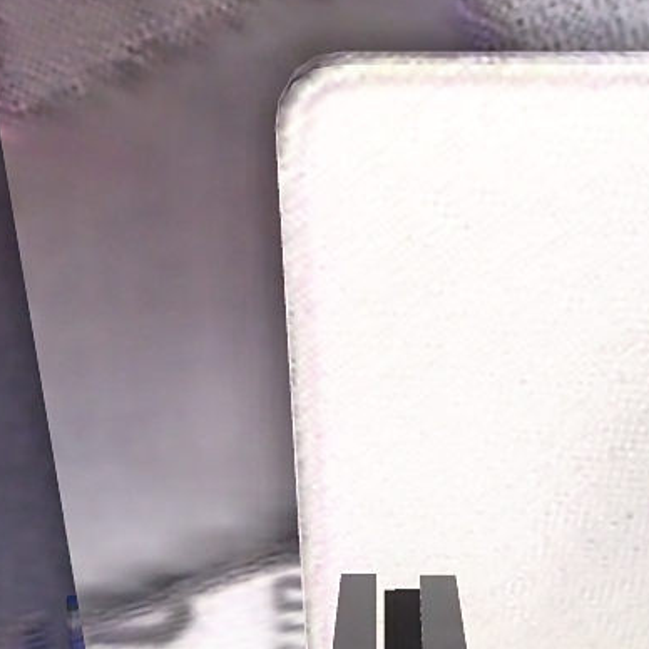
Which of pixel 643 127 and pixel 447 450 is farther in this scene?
pixel 447 450

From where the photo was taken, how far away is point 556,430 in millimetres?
136

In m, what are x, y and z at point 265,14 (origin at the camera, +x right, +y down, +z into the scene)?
(-0.007, -0.039, 0.125)

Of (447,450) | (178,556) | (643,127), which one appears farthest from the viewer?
(178,556)

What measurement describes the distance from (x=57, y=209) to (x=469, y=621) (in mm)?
86

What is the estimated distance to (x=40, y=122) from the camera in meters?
0.136

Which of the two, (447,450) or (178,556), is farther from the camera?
(178,556)

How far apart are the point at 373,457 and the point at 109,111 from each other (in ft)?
0.194

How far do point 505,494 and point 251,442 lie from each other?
4.0 centimetres

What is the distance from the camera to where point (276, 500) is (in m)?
0.160

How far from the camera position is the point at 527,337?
0.428ft

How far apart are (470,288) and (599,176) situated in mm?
21

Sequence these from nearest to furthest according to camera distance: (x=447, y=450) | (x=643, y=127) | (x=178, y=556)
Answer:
(x=643, y=127), (x=447, y=450), (x=178, y=556)

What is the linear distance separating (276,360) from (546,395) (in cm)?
4.0

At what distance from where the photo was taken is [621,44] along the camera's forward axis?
0.122 meters

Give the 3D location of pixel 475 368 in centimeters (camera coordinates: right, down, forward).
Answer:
(2.0, 0.6, 13.3)

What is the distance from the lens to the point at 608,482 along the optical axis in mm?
140

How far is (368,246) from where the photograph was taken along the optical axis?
0.414 ft

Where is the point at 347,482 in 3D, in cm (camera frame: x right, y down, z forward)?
(0.3, 2.3, 14.2)

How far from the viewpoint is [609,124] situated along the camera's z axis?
118 mm

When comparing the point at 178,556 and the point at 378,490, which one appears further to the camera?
the point at 178,556

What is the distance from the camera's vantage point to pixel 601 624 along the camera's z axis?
15.1 centimetres

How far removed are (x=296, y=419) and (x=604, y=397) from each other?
4.2 centimetres
